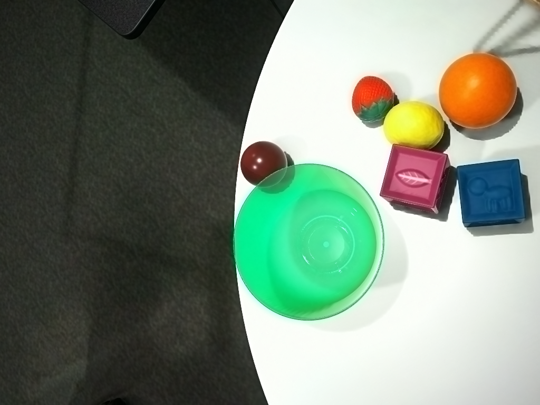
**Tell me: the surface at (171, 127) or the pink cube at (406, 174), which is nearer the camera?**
pink cube at (406, 174)

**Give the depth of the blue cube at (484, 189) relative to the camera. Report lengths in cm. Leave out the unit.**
50.1

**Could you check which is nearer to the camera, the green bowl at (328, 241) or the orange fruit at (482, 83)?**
orange fruit

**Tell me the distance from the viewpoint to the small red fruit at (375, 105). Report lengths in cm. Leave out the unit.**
56.0

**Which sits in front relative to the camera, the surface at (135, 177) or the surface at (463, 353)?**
surface at (463, 353)

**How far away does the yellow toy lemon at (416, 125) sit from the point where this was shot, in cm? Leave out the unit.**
52.8

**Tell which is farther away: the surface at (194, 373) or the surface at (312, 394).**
surface at (194, 373)

